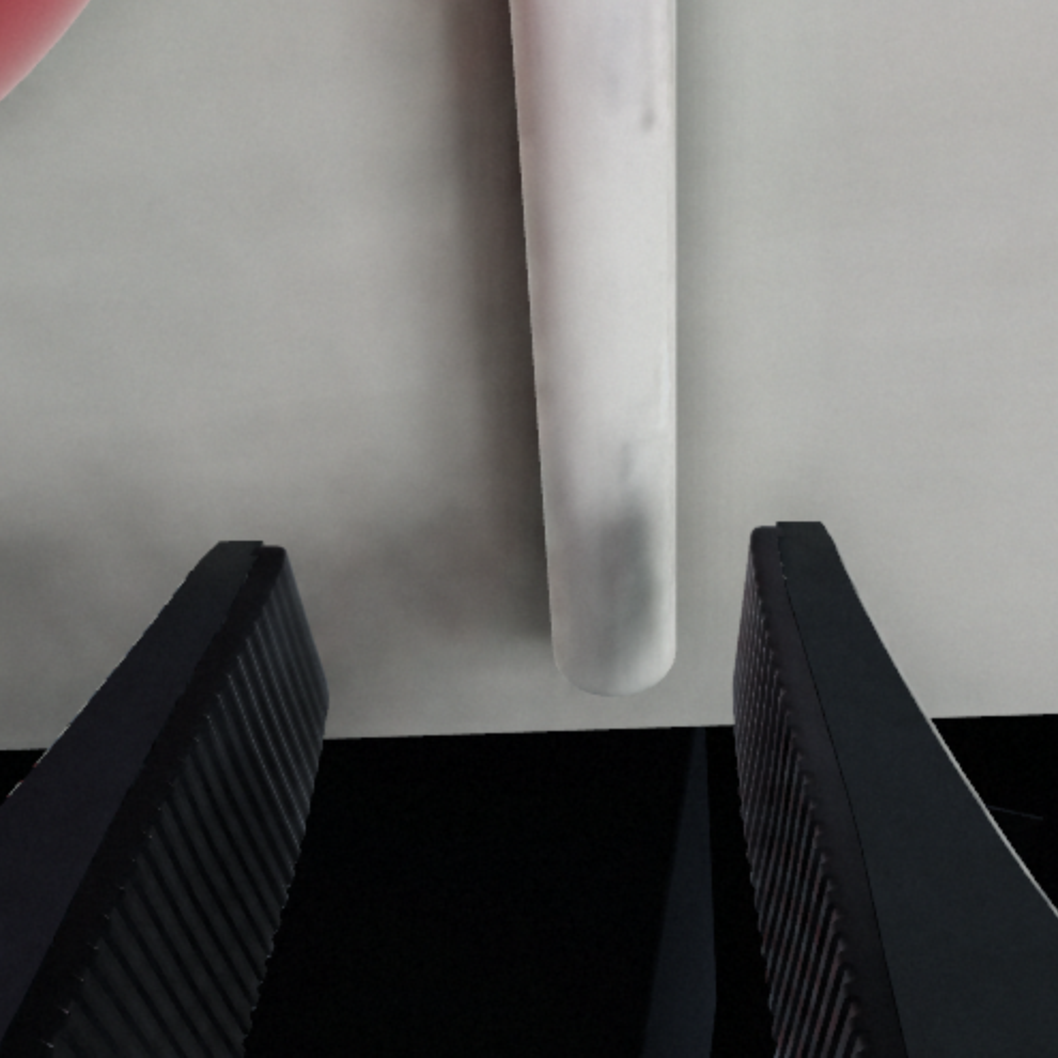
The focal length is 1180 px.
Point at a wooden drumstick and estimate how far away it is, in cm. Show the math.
Pixel: (618, 387)
Endpoints: (527, 261), (674, 261)
Size in the image = 674 - 527 = 147 px
Physical size ≈ 1.4 cm
Distance = focal length × physical size / size in the image = 1180 × 1.4 / 147 = 11.2 cm
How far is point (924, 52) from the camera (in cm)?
10.9
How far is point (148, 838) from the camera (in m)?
0.079
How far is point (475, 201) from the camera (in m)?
0.124
